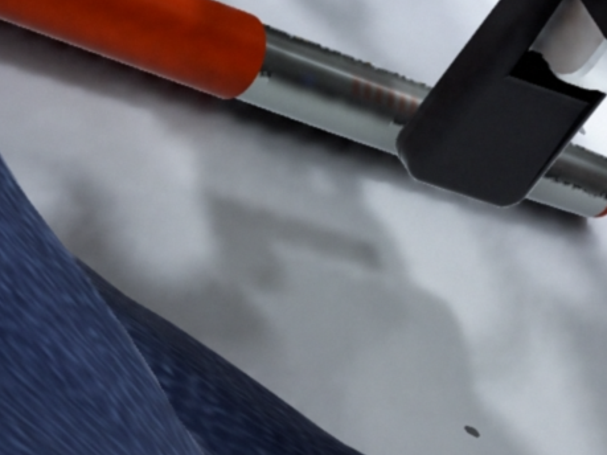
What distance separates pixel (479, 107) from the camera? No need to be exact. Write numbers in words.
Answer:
Twenty-two inches
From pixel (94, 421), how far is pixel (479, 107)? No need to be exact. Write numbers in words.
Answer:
Seven inches
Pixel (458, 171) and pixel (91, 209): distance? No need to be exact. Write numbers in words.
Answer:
Two inches
